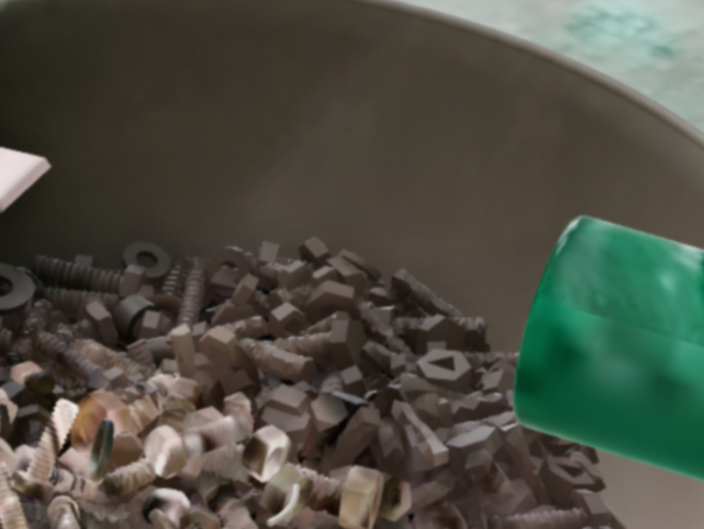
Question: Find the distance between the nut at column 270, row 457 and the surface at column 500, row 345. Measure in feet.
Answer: ~0.4 ft

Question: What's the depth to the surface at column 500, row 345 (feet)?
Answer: ~4.1 ft

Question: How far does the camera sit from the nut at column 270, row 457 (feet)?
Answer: ~3.8 ft

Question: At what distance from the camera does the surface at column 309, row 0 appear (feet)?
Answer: ~4.2 ft

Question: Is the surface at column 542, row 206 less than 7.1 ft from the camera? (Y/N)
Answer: Y

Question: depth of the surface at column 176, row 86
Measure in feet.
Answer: ~4.2 ft

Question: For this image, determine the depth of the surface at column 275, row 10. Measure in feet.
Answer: ~4.2 ft

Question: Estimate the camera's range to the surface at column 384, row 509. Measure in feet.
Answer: ~3.9 ft

